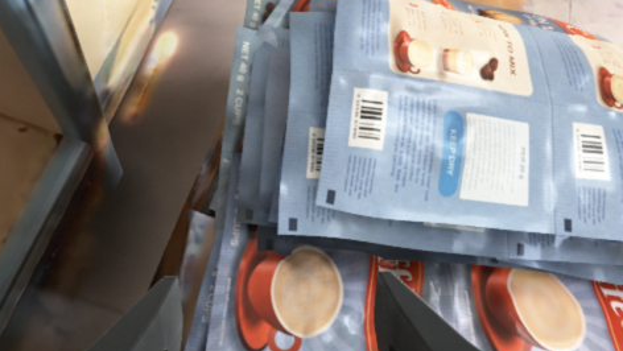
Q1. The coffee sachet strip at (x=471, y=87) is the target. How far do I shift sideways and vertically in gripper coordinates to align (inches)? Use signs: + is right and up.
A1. [4.2, -0.6]

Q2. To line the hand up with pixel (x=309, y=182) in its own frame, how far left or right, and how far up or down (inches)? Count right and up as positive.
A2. [0.7, -2.0]

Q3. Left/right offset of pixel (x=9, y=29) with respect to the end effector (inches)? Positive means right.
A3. -6.3

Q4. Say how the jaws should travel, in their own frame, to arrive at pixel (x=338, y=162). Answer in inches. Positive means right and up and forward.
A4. [1.2, -1.7, 5.3]

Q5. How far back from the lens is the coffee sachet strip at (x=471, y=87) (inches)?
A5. 10.8

